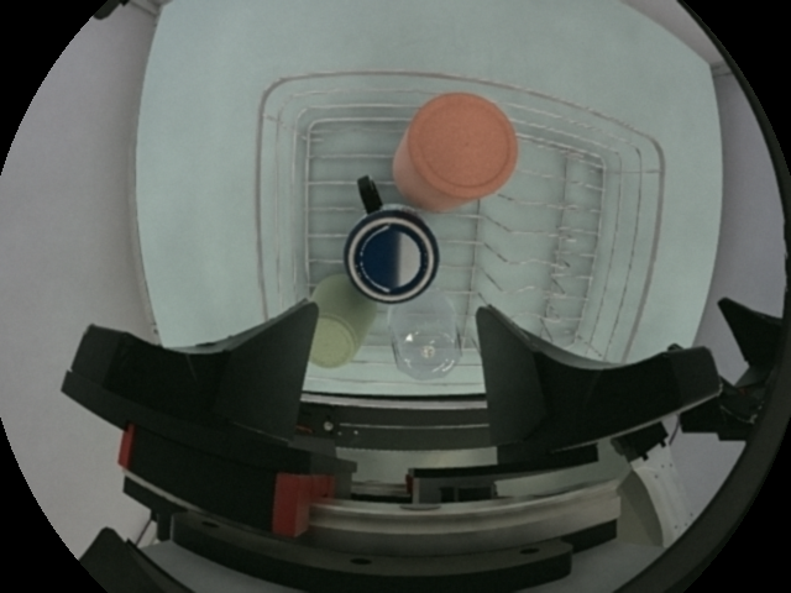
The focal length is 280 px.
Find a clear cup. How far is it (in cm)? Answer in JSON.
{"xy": [433, 326], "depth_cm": 25.1}
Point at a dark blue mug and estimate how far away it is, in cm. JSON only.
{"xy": [380, 243], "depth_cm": 23.0}
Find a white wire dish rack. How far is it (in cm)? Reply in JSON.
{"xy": [441, 75], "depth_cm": 17.6}
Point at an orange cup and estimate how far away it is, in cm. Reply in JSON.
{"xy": [443, 140], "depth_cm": 14.0}
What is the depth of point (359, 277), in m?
0.237
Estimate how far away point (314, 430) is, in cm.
41.7
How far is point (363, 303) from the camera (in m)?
0.294
